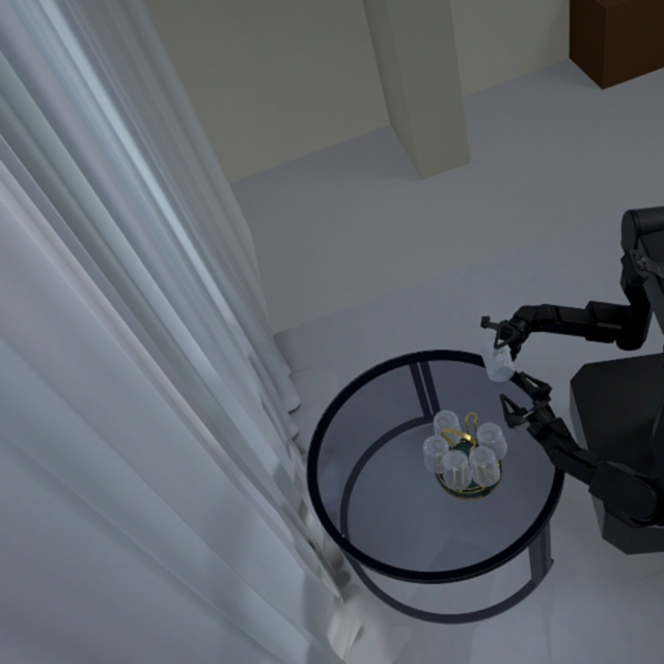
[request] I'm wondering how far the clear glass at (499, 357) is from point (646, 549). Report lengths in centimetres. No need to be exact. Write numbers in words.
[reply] eighty-three centimetres
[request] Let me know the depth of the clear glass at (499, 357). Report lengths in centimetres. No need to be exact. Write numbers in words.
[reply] one hundred eighty-seven centimetres
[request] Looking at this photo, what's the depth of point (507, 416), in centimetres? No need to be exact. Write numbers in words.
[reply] one hundred eighty-five centimetres
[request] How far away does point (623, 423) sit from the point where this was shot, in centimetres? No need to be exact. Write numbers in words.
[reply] two hundred twenty-one centimetres
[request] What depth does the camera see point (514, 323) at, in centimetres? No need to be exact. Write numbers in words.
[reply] one hundred ninety-seven centimetres
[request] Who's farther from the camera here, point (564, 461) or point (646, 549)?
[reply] point (646, 549)
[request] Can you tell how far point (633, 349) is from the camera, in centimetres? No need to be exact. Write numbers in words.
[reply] two hundred three centimetres
